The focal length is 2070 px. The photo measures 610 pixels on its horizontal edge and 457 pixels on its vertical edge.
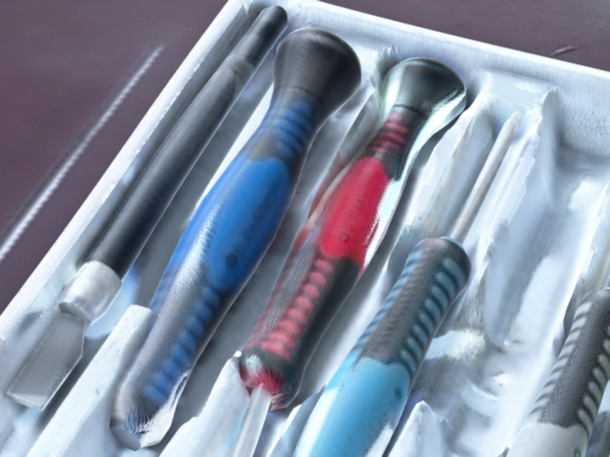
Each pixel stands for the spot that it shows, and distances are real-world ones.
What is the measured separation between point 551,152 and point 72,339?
11.6 cm

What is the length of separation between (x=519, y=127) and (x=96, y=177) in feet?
0.299

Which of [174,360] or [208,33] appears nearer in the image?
[174,360]

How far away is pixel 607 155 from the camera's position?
17.45 inches

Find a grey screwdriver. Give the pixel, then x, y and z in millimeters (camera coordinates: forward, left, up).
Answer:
(602,336), at (379, -55, -20)

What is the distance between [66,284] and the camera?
0.391 metres

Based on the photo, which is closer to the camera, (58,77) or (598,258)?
(598,258)

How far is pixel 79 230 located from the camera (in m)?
0.396

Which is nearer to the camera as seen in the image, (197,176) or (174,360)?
(174,360)

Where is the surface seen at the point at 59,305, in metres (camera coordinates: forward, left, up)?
(0.388, 0.046, -0.015)

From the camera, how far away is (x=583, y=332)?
14.96 inches

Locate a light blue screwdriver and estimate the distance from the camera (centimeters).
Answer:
[349,418], 36.5 centimeters

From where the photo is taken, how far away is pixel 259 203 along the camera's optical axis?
400 millimetres

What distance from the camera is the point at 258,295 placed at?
0.406 meters

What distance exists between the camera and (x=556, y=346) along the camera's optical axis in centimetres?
38.9

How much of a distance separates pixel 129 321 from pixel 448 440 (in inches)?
2.47

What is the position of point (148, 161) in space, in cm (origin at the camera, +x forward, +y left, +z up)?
(41.7, 3.2, 1.4)

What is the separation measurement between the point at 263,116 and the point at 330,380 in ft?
0.246

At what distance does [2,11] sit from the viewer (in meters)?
0.487
